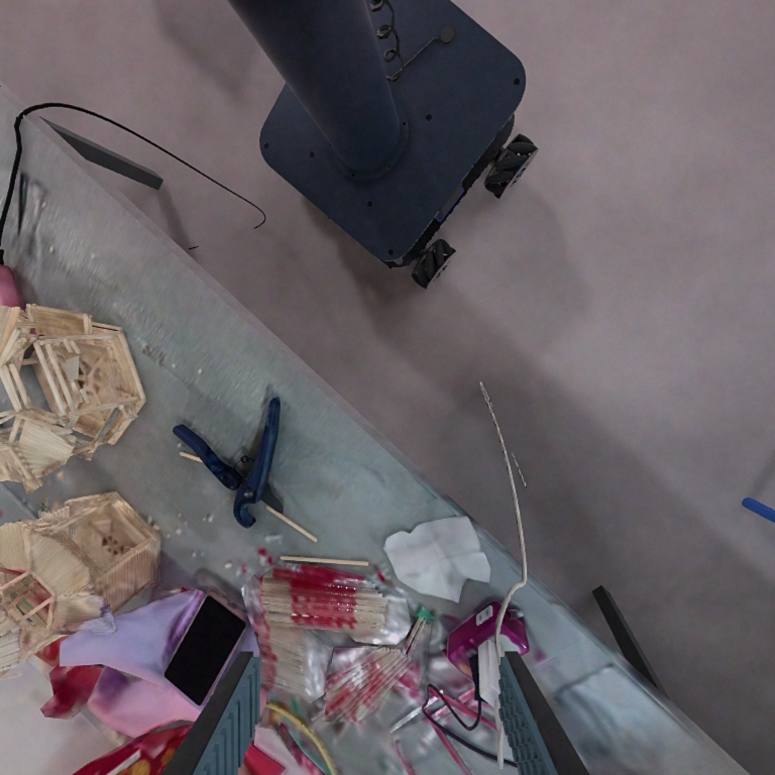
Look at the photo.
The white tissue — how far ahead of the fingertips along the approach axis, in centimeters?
~29.3 centimetres

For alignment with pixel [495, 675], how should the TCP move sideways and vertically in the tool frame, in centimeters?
12.6 centimetres right, 22.0 centimetres down

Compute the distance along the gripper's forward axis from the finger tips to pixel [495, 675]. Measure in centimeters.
~23.3 centimetres

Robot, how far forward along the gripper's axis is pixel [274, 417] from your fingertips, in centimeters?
~28.3 centimetres

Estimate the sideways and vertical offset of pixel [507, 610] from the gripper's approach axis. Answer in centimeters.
15.8 centimetres right, 18.3 centimetres down

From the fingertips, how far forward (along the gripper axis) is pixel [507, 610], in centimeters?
~28.7 centimetres

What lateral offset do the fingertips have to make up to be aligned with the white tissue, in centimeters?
6.5 centimetres right

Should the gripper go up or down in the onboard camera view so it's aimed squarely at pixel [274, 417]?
Up

